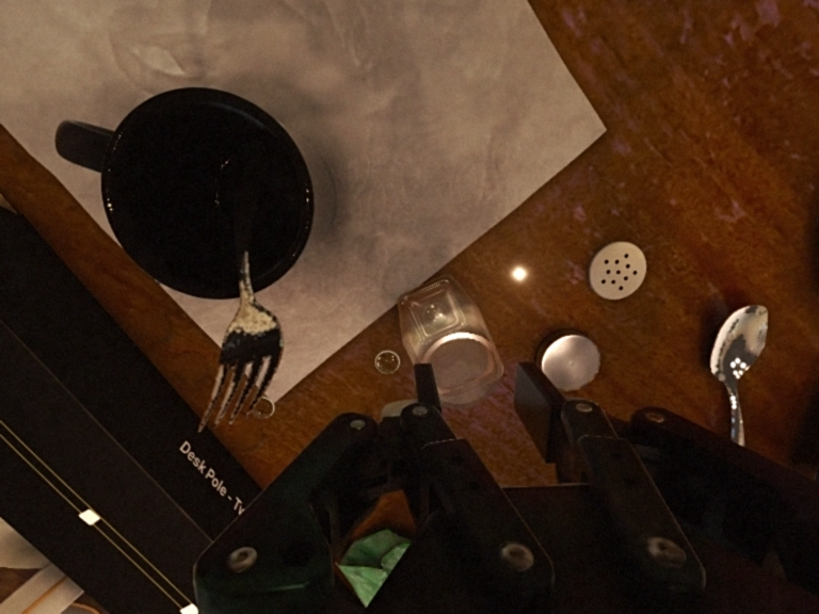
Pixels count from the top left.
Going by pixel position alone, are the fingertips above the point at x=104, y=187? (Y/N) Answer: N
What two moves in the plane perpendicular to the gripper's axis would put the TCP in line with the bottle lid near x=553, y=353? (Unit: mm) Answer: right 78 and down 31
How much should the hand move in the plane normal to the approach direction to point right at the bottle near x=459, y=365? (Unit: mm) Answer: right 6 and down 20
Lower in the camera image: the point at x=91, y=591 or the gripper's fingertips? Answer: the point at x=91, y=591
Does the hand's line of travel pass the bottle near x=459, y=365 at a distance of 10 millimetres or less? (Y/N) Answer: N
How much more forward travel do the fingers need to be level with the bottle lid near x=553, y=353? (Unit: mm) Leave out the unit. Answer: 106
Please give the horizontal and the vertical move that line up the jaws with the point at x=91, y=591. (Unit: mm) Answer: left 214 and down 155
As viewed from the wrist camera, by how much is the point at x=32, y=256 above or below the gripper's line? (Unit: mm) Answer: up 39
